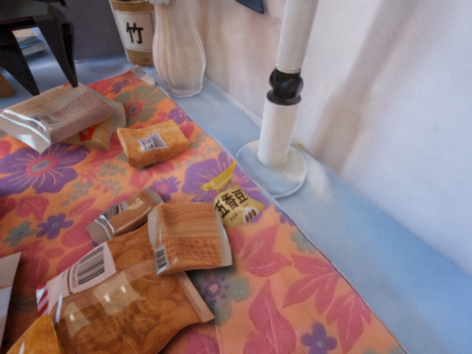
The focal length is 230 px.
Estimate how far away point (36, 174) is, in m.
0.321
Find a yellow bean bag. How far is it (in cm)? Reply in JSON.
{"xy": [233, 211], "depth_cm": 26.9}
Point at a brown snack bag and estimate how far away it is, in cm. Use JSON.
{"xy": [90, 311], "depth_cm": 18.6}
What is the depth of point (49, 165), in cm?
33.3
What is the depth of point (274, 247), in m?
0.251
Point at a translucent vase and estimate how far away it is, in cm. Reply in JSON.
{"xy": [169, 49], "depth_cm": 40.1}
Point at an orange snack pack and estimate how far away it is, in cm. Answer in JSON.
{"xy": [150, 144], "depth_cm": 32.3}
